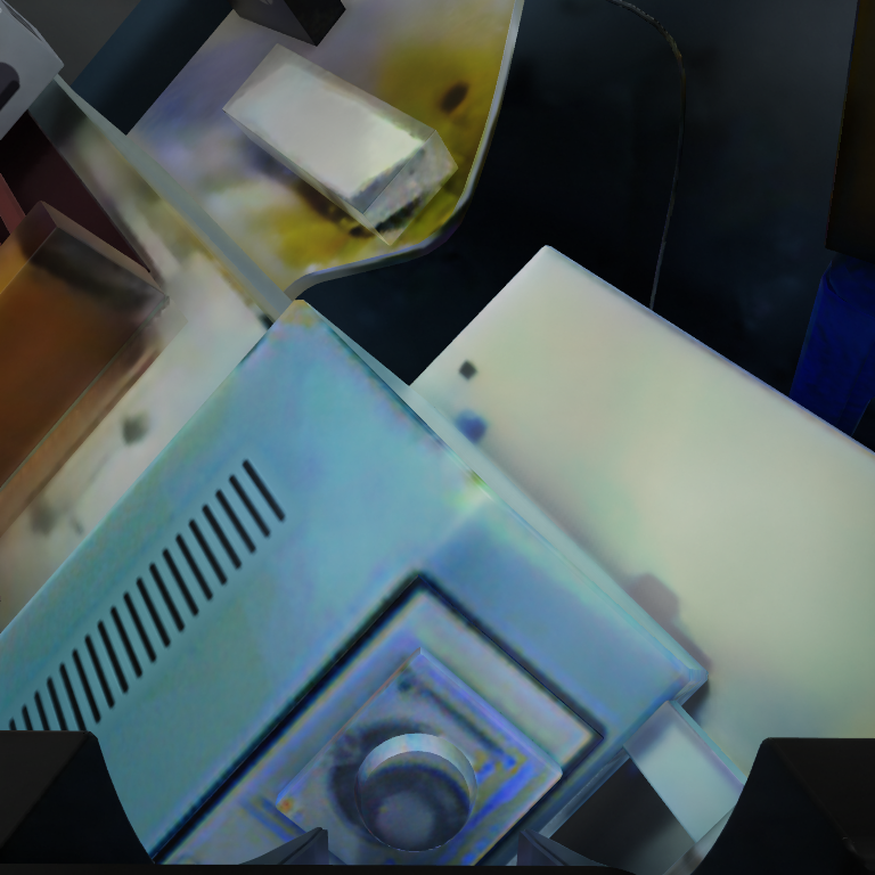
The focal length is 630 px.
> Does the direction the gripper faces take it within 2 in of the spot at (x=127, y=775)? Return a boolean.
false
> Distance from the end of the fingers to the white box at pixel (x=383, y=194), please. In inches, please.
about 15.5 in
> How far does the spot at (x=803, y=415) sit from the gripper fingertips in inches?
about 7.3 in
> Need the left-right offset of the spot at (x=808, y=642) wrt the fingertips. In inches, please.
4.8 in to the right
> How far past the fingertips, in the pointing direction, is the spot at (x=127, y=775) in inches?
about 1.2 in
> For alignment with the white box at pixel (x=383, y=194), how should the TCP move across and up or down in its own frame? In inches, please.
1.2 in to the left, 6.3 in up
